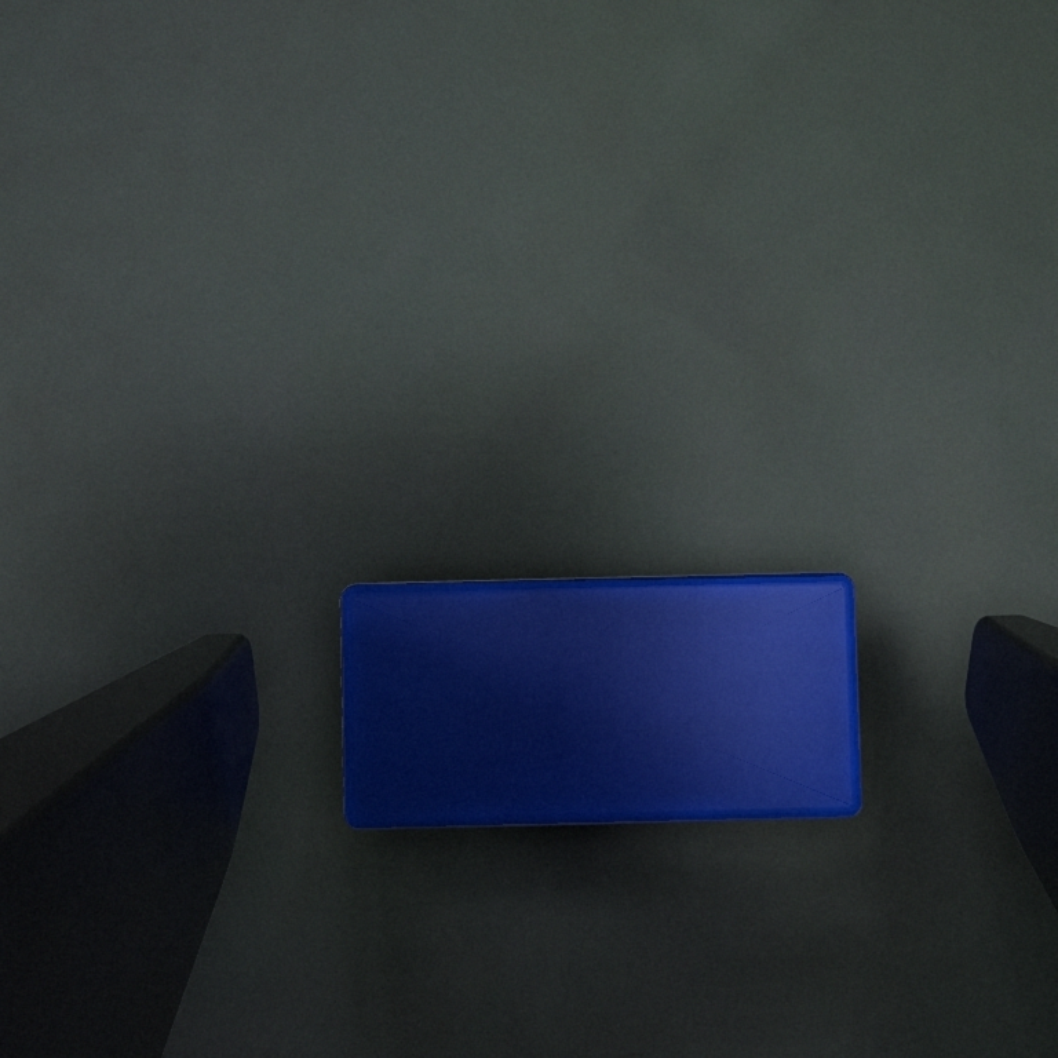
object width the blue block: 1.0 inches.
the blue block length: 2.2 inches.
